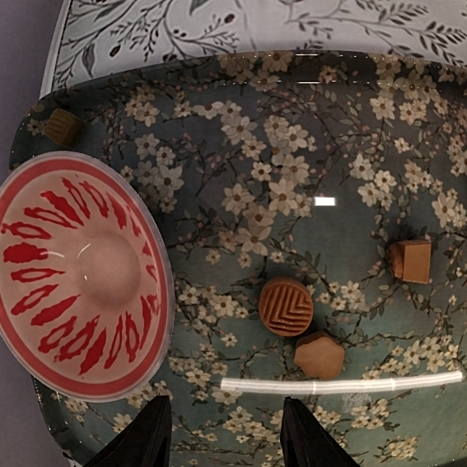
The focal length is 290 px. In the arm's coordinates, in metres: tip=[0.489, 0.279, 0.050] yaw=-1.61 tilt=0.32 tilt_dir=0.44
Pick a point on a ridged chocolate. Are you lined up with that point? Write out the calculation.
Ridged chocolate: at (67, 122)
Going straight down, the gripper lands at: (248, 331)
Offset right in the image: about -0.117 m
Offset up in the image: about 0.125 m
Image right, in the arm's axes = (cos(yaw), sin(yaw)) = (cos(-1.61), sin(-1.61)) = (-0.039, -0.999)
Image up, in the arm's axes = (-sin(yaw), cos(yaw)) = (0.999, -0.039)
Move = offset right * image right + offset up * image up = -0.117 * (-0.039, -0.999) + 0.125 * (0.999, -0.039) = (0.129, 0.112) m
Goal = tip + move = (0.489, 0.279) + (0.129, 0.112) = (0.618, 0.391) m
Length of the move = sqrt(0.129^2 + 0.112^2) = 0.171 m
Lined up (within 0.02 m)? 0.171 >= 0.02, so no
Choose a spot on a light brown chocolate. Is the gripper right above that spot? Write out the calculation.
Light brown chocolate: at (324, 361)
Going straight down, the gripper lands at: (248, 331)
Offset right in the image: about 0.043 m
Offset up in the image: about -0.010 m
Image right, in the arm's axes = (cos(yaw), sin(yaw)) = (cos(-1.61), sin(-1.61)) = (-0.039, -0.999)
Image up, in the arm's axes = (-sin(yaw), cos(yaw)) = (0.999, -0.039)
Move = offset right * image right + offset up * image up = 0.043 * (-0.039, -0.999) + (-0.010) * (0.999, -0.039) = (-0.012, -0.043) m
Goal = tip + move = (0.489, 0.279) + (-0.012, -0.043) = (0.477, 0.236) m
Length of the move = sqrt((-0.012)^2 + (-0.043)^2) = 0.045 m
Lined up (within 0.02 m)? 0.045 >= 0.02, so no
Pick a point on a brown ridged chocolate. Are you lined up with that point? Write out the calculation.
Brown ridged chocolate: at (293, 313)
Going straight down, the gripper lands at: (248, 331)
Offset right in the image: about 0.023 m
Offset up in the image: about 0.018 m
Image right, in the arm's axes = (cos(yaw), sin(yaw)) = (cos(-1.61), sin(-1.61)) = (-0.039, -0.999)
Image up, in the arm's axes = (-sin(yaw), cos(yaw)) = (0.999, -0.039)
Move = offset right * image right + offset up * image up = 0.023 * (-0.039, -0.999) + 0.018 * (0.999, -0.039) = (0.017, -0.024) m
Goal = tip + move = (0.489, 0.279) + (0.017, -0.024) = (0.506, 0.255) m
Length of the move = sqrt(0.017^2 + (-0.024)^2) = 0.029 m
Lined up (within 0.02 m)? 0.029 >= 0.02, so no
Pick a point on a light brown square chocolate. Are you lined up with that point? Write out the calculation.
Light brown square chocolate: at (403, 254)
Going straight down, the gripper lands at: (248, 331)
Offset right in the image: about 0.079 m
Offset up in the image: about 0.049 m
Image right, in the arm's axes = (cos(yaw), sin(yaw)) = (cos(-1.61), sin(-1.61)) = (-0.039, -0.999)
Image up, in the arm's axes = (-sin(yaw), cos(yaw)) = (0.999, -0.039)
Move = offset right * image right + offset up * image up = 0.079 * (-0.039, -0.999) + 0.049 * (0.999, -0.039) = (0.046, -0.081) m
Goal = tip + move = (0.489, 0.279) + (0.046, -0.081) = (0.535, 0.198) m
Length of the move = sqrt(0.046^2 + (-0.081)^2) = 0.093 m
Lined up (within 0.02 m)? 0.093 >= 0.02, so no
